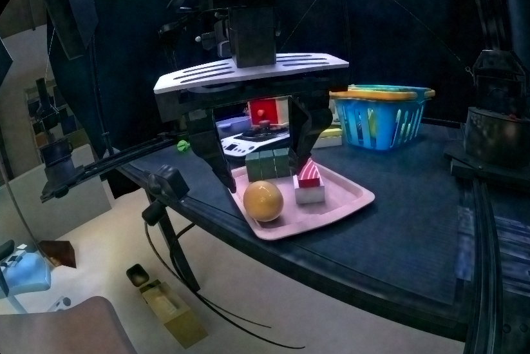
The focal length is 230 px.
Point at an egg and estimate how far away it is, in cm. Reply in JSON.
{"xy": [271, 201], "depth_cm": 22.7}
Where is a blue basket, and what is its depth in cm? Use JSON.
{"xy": [380, 98], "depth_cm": 35.5}
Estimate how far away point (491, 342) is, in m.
0.077
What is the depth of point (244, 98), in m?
0.156
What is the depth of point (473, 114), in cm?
27.7
